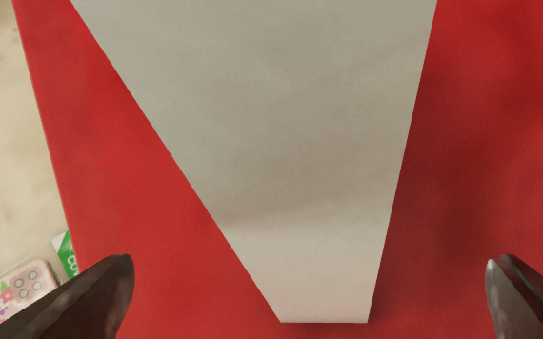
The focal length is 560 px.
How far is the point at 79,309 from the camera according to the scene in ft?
0.236

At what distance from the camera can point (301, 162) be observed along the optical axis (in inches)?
2.64

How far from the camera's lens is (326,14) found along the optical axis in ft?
0.142

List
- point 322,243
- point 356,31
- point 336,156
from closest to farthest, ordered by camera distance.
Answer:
point 356,31 < point 336,156 < point 322,243

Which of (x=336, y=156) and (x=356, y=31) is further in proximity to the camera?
(x=336, y=156)

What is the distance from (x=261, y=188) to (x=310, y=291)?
0.063 metres

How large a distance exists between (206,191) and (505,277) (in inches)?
1.68

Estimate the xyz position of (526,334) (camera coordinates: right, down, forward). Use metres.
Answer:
(0.031, 0.020, 0.064)

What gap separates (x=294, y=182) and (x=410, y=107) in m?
0.023

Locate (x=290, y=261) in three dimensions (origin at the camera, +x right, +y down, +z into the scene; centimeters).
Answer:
(0.4, 1.8, 10.8)

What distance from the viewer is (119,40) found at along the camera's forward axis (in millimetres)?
48

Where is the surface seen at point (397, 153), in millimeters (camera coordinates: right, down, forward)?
(15, -2, 63)

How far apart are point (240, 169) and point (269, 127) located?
1.2cm

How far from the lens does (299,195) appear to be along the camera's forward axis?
7.7 cm

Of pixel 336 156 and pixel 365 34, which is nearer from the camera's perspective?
pixel 365 34

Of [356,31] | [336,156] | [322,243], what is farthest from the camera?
[322,243]

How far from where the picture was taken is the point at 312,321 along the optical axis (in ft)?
0.557

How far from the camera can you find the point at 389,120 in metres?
0.057

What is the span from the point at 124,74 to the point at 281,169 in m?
0.023

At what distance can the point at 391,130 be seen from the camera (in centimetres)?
5.9

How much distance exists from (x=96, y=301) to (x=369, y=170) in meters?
0.040

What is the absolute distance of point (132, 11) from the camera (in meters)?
0.045
